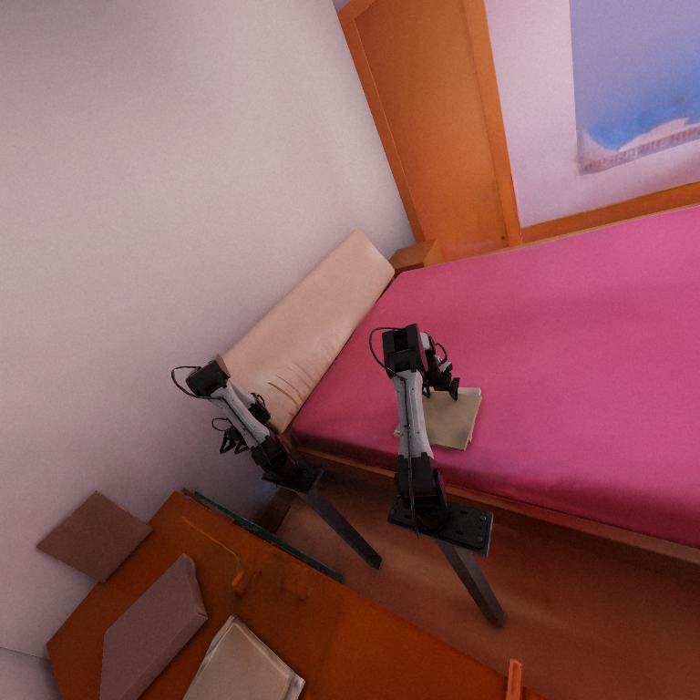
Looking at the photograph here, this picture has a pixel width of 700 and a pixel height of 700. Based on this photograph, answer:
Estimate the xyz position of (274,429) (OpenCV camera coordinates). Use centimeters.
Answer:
(-35.2, 37.4, 140.8)

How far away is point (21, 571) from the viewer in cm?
88.4

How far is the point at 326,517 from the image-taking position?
100.2 cm

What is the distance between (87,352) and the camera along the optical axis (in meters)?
1.029

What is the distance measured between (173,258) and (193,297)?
0.174 metres

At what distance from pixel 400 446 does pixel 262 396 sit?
3.037 feet

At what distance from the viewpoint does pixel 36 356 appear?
93.2 cm

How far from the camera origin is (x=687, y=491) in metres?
0.641

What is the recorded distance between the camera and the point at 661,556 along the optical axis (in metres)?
0.700

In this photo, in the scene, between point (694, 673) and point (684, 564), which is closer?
point (684, 564)

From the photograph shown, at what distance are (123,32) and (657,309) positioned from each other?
221.6cm

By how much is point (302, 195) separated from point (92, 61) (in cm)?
102.9

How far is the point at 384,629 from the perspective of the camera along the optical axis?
578mm

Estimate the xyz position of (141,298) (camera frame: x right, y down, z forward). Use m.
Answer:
(-0.809, -0.200, 1.167)

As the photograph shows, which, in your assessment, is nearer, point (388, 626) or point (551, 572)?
point (388, 626)

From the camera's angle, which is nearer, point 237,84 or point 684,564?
point 684,564

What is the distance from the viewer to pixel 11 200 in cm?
90.9
